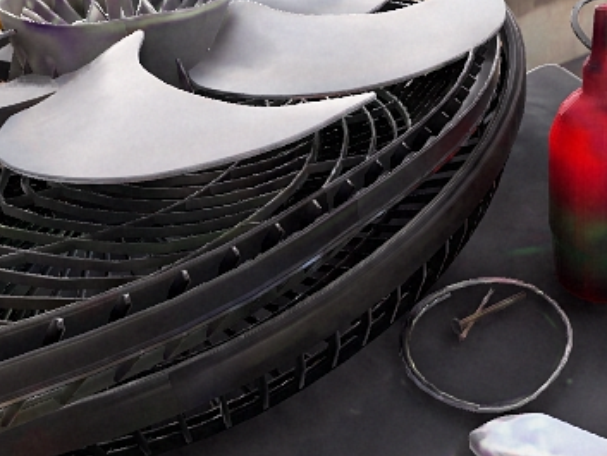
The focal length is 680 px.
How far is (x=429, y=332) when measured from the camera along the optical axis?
295 millimetres

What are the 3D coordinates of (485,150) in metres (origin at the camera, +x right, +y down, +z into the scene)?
(0.075, -0.032, 0.272)

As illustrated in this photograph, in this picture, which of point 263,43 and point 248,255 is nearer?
point 248,255

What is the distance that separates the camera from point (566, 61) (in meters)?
0.646

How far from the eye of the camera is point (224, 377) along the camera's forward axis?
0.221 meters

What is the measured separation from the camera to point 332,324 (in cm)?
23.2

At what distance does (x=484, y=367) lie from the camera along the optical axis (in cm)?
27.5

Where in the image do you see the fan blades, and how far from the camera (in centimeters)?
[129,86], 26.8 centimeters

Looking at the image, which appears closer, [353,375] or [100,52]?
[353,375]

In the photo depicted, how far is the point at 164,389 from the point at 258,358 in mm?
31

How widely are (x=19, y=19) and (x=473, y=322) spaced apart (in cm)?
25.4

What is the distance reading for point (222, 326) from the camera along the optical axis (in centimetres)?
21.4

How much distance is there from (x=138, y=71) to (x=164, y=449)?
0.148 metres

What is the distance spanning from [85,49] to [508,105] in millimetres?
200

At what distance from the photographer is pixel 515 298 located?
0.296 metres

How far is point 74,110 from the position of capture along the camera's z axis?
270 mm

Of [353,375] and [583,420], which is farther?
[353,375]

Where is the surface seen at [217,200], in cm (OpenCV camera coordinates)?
(-3.4, -1.1, 27.6)
